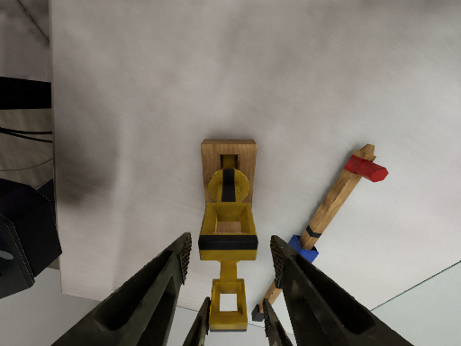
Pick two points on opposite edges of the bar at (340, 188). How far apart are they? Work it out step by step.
Actual size ≈ 17.7 cm
Opposite edges: (301, 245), (371, 144)
Size in pixels = √((371 - 301)² + (245 - 144)²) = 123 px
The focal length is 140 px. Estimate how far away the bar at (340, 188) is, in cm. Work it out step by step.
Distance = focal length × actual size / size in pixels = 140 × 17.7 / 123 = 20.1 cm
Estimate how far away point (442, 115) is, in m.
0.17
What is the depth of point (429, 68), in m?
0.15
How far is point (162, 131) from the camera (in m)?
0.18
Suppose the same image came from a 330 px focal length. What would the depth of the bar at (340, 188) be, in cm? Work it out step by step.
Distance = focal length × actual size / size in pixels = 330 × 17.7 / 123 = 47.5 cm
